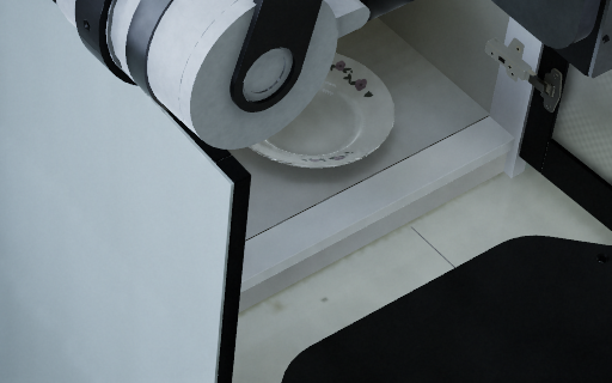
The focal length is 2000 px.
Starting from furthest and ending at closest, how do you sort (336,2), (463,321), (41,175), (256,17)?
(463,321)
(41,175)
(336,2)
(256,17)

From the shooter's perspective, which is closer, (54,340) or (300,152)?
(54,340)

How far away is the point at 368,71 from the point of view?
2.440m

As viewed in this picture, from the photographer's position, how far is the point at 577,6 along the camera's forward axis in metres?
1.193

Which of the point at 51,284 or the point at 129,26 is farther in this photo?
the point at 51,284

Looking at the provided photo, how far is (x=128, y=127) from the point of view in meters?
1.461

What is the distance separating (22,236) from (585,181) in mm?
866

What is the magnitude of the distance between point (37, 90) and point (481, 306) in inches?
20.76

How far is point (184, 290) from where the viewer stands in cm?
149.0

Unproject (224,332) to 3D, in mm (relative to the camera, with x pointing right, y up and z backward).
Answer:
(-60, -104, -1473)

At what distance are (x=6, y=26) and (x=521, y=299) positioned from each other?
59.6 cm

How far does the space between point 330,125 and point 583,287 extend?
579 mm

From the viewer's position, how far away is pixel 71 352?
1.738 meters

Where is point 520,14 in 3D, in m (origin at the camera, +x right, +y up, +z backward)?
(0.133, 0.110, -1.241)

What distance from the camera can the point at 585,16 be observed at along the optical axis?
1197mm

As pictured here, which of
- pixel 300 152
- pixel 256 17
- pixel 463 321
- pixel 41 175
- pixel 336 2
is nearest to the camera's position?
pixel 256 17

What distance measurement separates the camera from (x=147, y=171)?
57.60 inches

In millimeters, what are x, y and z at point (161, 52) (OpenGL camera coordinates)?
(-74, 72, -1028)

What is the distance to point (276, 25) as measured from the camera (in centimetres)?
102.3

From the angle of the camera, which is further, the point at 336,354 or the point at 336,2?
the point at 336,354

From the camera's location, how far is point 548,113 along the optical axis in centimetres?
237.1

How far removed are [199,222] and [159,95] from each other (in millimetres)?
382

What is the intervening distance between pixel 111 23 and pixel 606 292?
0.963 metres
